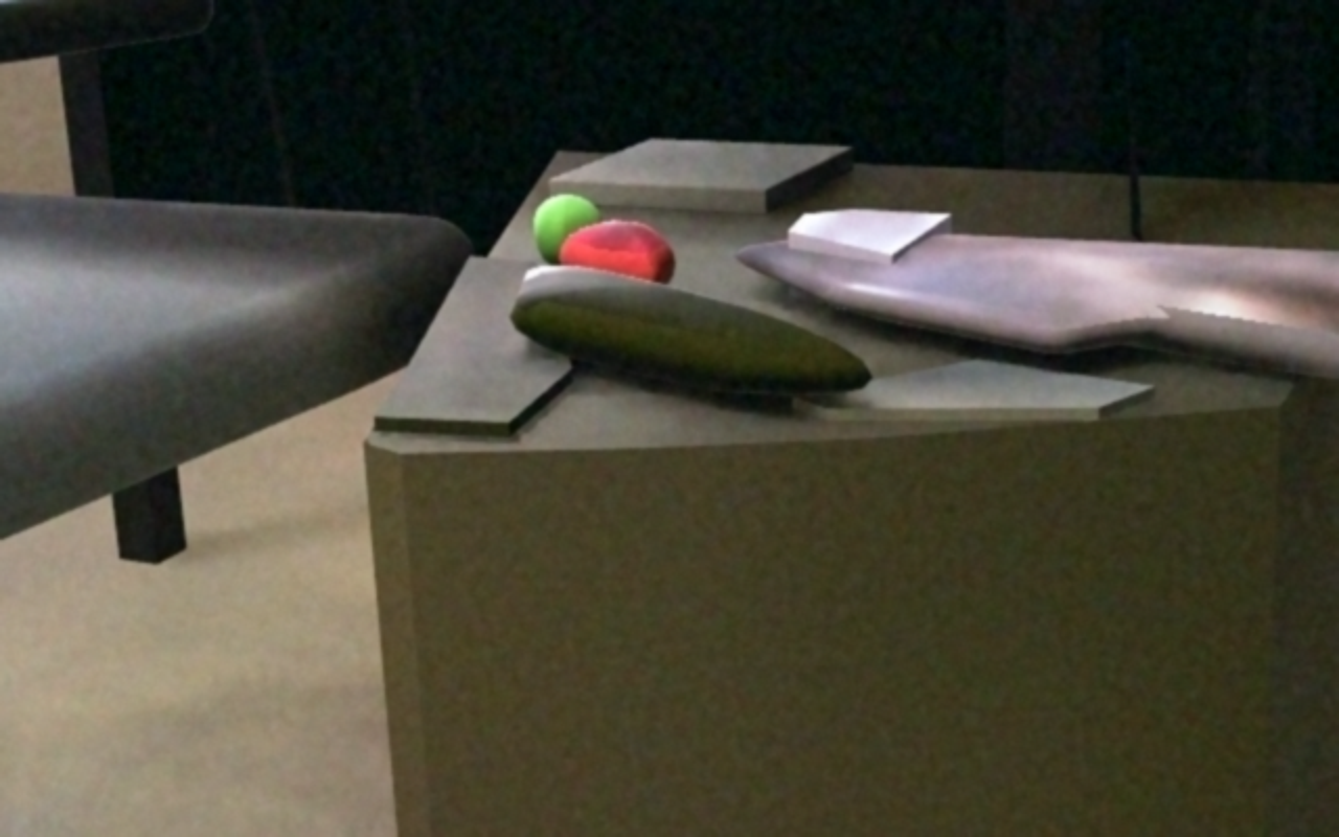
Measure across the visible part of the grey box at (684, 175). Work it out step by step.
Actual span: about 12.6 cm
Edge pixels: (567, 171), (832, 181)
Apparent span = sqrt((832 - 567)^2 + (181 - 171)^2) = 265 px
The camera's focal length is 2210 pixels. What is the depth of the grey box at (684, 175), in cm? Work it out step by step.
Distance from the camera = focal length * actual span / apparent span = 2210 * 12.6 / 265 = 105.1 cm
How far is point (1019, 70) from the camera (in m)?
1.078
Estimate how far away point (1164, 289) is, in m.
0.736
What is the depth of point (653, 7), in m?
1.919
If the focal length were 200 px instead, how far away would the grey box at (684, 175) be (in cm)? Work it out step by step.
Distance from the camera = focal length * actual span / apparent span = 200 * 12.6 / 265 = 9.5 cm
